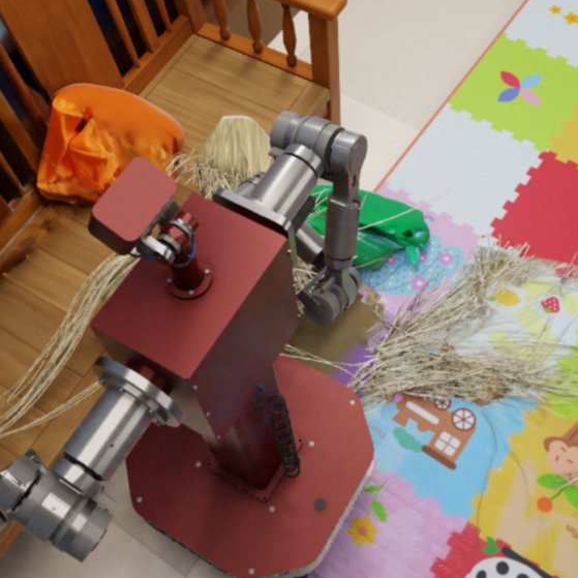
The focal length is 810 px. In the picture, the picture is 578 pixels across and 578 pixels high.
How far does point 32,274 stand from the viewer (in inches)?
82.77

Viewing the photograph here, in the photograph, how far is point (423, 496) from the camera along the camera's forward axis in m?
2.17

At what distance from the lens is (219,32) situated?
2432 mm

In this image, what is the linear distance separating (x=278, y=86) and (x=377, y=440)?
3.454 ft

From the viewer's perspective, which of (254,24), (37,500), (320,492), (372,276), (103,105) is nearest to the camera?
(37,500)

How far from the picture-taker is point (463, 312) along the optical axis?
93.90 inches

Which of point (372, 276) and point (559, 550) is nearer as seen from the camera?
point (559, 550)

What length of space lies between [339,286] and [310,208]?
7.40 inches

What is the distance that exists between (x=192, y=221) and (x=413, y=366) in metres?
1.36

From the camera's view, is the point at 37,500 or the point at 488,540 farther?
the point at 488,540

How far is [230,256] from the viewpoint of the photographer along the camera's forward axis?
1196mm

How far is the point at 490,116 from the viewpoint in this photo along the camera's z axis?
9.088 ft

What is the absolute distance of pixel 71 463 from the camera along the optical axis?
1118mm

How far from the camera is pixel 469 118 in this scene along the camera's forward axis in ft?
9.10

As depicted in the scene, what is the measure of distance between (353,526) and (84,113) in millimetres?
1288

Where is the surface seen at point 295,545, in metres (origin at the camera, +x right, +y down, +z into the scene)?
(0.014, 0.574, 1.822)

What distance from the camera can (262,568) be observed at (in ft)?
5.92

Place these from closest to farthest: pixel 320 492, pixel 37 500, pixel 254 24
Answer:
pixel 37 500 → pixel 320 492 → pixel 254 24

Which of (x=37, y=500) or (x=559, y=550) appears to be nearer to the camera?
(x=37, y=500)

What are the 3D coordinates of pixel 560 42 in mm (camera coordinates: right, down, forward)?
(983, -889, 2906)

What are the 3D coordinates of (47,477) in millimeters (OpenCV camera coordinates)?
(-329, 256, 1110)

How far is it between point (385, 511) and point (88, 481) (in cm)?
121.7

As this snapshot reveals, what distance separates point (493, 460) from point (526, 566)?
0.917 feet
